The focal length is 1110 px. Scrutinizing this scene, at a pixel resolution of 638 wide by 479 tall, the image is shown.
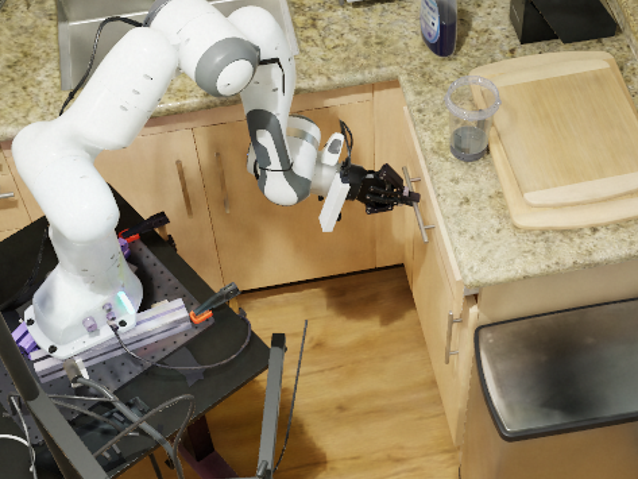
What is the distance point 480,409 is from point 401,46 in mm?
803

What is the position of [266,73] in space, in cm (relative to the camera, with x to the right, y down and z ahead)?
(-8.9, -28.1, 189.1)

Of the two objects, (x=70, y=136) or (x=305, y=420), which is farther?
(x=305, y=420)

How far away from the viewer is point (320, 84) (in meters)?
2.375

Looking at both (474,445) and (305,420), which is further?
(305,420)

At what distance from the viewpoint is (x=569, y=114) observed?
2.231 m

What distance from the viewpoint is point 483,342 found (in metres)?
2.196

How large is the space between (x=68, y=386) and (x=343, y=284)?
116.5 centimetres

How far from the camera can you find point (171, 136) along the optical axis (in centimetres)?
246.4

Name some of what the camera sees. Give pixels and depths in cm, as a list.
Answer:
- wooden cutting board (625, 209): 209.8 cm
- pedal bin (560, 420): 208.1 cm
- dish soap (441, 34): 233.5 cm
- black knife block (560, 3): 230.6 cm
- clear cup (463, 101): 218.1 cm

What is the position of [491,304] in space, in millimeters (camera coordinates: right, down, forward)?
(341, 128, 2177)

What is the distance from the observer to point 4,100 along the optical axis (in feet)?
7.799

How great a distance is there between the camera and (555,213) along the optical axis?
6.891 ft

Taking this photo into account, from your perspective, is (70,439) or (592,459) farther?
(592,459)

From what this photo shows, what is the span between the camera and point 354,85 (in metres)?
2.395

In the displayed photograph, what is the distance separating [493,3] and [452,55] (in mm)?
195

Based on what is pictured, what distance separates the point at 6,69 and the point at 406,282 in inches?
48.29

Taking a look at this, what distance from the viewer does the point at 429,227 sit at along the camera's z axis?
7.284 ft
